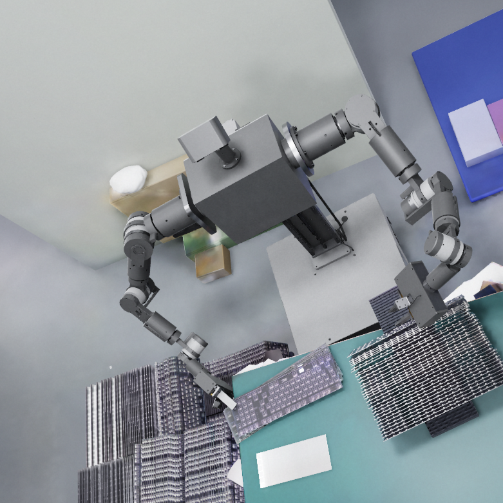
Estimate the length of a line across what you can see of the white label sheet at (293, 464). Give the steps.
Real size ≈ 10.6 cm
Opposite edges: (288, 444), (297, 478)
Size in pixels = √((297 - 288)² + (478 - 444)²) = 35 px
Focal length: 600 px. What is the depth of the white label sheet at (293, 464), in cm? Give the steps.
Depth = focal length × real size / size in pixels = 600 × 10.6 / 35 = 181.7 cm
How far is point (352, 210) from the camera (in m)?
2.591
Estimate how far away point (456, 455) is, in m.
1.635
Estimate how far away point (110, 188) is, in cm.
290.2
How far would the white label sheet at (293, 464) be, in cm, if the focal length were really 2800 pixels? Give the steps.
Depth = focal length × real size / size in pixels = 2800 × 10.6 / 35 = 848.0 cm
